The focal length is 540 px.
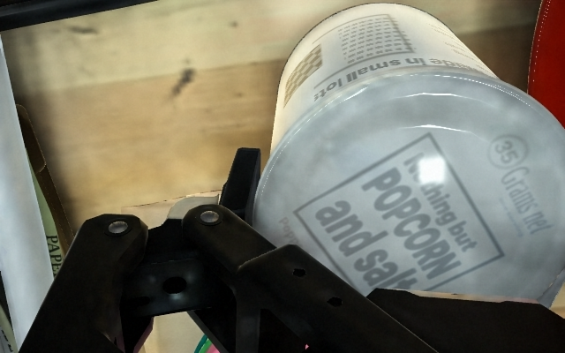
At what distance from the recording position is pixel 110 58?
201mm

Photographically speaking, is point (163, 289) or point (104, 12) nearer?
point (163, 289)

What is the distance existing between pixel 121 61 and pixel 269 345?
138 millimetres

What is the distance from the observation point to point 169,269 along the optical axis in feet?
0.367

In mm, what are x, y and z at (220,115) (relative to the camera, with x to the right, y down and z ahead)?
(-24, -24, 209)

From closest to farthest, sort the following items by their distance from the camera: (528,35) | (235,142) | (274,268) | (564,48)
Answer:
(274,268), (564,48), (528,35), (235,142)

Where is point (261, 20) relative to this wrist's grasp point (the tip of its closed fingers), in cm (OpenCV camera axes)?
(-4.4, -5.2, 2.1)

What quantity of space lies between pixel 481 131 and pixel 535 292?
0.156 feet

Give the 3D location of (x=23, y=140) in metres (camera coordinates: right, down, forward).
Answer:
(-0.095, -0.013, 0.197)

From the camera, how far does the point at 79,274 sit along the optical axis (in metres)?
0.096

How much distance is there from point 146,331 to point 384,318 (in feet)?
0.190

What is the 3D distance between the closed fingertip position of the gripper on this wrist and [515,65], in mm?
65

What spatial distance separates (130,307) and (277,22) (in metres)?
0.118

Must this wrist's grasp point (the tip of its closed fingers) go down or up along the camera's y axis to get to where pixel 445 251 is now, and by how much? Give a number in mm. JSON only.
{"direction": "down", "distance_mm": 22}

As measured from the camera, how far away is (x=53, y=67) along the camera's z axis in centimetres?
20.4

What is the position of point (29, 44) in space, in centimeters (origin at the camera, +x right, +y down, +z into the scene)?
(-9.4, -4.9, 20.0)

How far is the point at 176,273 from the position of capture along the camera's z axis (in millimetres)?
113

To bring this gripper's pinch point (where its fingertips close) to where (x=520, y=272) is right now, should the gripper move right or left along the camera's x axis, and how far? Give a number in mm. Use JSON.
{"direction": "right", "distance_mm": 22}

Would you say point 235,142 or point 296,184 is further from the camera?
point 235,142

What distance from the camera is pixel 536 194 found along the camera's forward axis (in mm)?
123

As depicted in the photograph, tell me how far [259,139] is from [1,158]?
0.094m

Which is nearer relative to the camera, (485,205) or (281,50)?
(485,205)

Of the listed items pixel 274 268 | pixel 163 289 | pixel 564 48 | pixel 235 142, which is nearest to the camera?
pixel 274 268

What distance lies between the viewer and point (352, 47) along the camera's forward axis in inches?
5.75

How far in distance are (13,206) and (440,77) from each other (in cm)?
16.4

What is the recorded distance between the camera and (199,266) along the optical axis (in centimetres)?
11.4

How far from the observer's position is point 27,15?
0.192 metres
